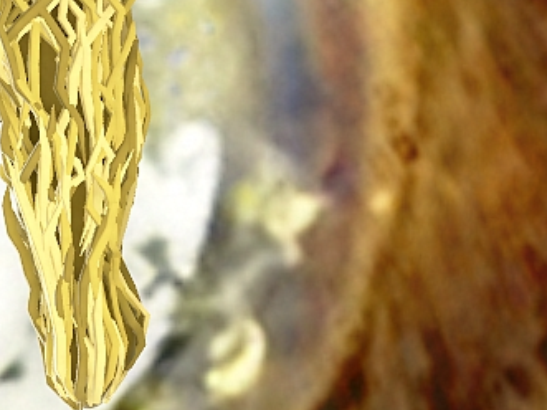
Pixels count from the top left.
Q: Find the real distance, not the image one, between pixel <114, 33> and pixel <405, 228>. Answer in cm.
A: roughly 8 cm
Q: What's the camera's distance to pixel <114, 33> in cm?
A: roughly 26 cm
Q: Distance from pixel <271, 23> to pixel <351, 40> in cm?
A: roughly 2 cm
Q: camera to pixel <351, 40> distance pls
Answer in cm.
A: roughly 27 cm
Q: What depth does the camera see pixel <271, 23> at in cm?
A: roughly 27 cm
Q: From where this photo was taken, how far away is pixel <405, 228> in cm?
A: roughly 26 cm
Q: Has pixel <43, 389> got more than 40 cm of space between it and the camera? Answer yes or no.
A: no
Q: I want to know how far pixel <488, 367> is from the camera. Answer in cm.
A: roughly 22 cm
